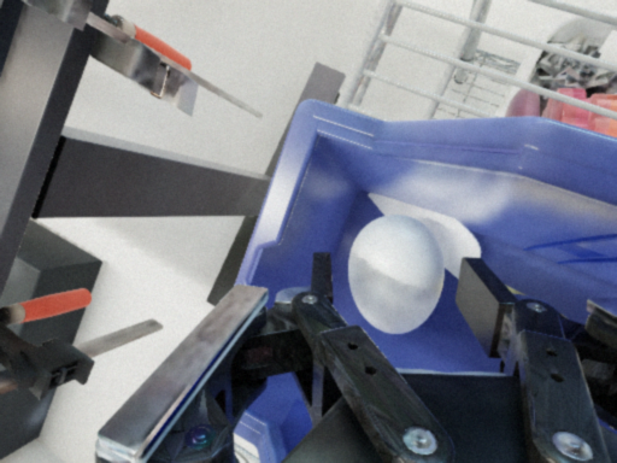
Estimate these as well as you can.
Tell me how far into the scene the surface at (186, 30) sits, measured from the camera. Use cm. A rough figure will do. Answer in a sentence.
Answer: The distance between the lens and the surface at (186, 30) is 104 cm.
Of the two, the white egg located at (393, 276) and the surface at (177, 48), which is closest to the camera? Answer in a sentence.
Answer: Looking at the white egg located at (393, 276) and the surface at (177, 48), the camera sits closer to the white egg located at (393, 276).
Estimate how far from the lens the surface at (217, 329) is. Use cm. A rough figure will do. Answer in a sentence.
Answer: The surface at (217, 329) is at a depth of 10 cm.
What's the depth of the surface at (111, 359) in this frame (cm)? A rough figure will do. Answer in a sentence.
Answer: The depth at the surface at (111, 359) is 115 cm.
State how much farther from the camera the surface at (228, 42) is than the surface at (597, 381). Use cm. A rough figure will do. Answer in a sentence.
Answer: From the viewpoint, the surface at (228, 42) is farther than the surface at (597, 381) by approximately 90 cm.
